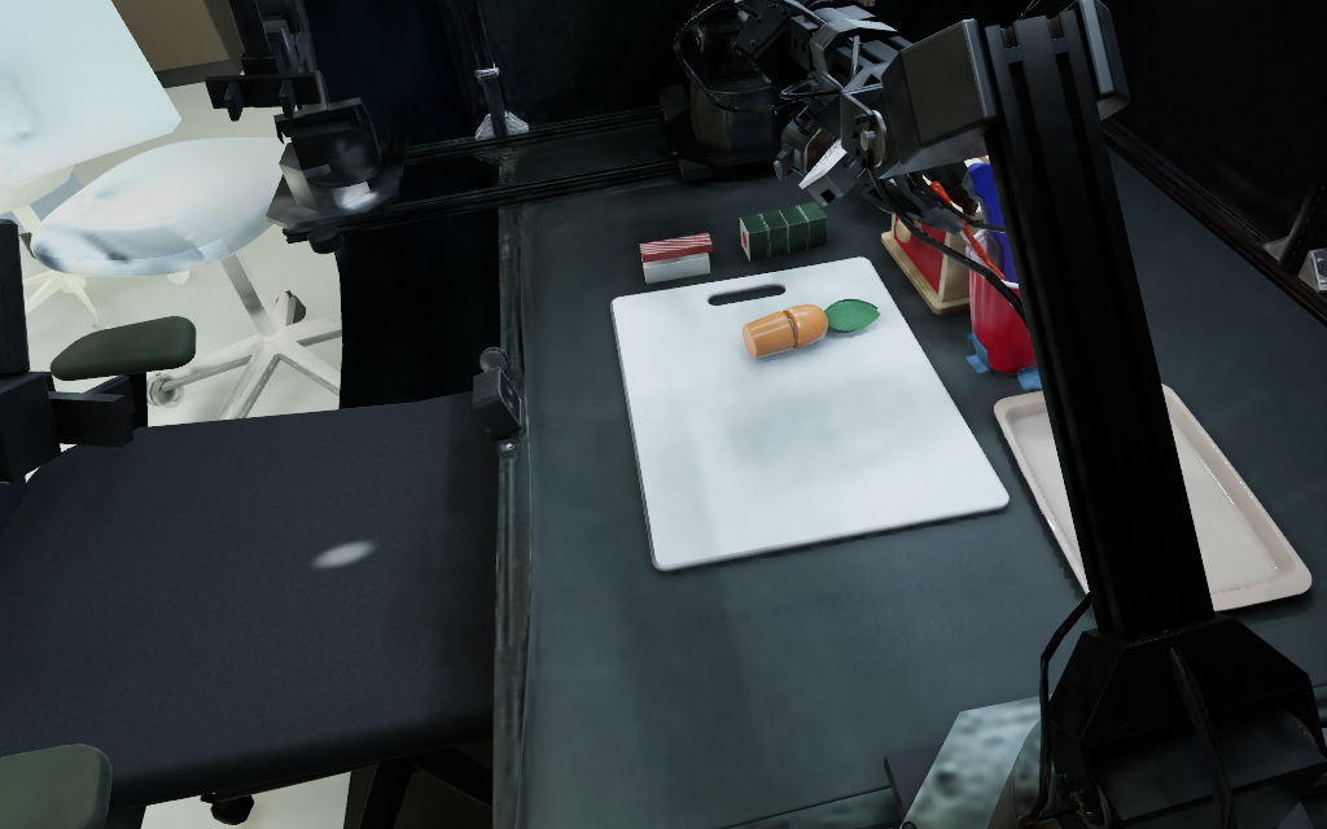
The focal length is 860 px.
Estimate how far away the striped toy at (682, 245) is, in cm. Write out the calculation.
Actual size: about 7.6 cm
Edge pixels: (641, 253), (711, 241)
Size in the image = sqrt((711 - 641)^2 + (253 - 241)^2) = 71 px
Distance = focal length * actual size / size in the image = 860 * 7.6 / 71 = 92.1 cm
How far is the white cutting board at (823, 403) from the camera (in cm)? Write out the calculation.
Actual size: about 27.8 cm
Edge pixels: (632, 436), (943, 384)
Size in the image = sqrt((943 - 632)^2 + (436 - 384)^2) = 315 px
Distance = focal length * actual size / size in the image = 860 * 27.8 / 315 = 75.9 cm
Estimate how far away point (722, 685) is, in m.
0.580
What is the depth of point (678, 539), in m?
0.667
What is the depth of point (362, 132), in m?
1.054
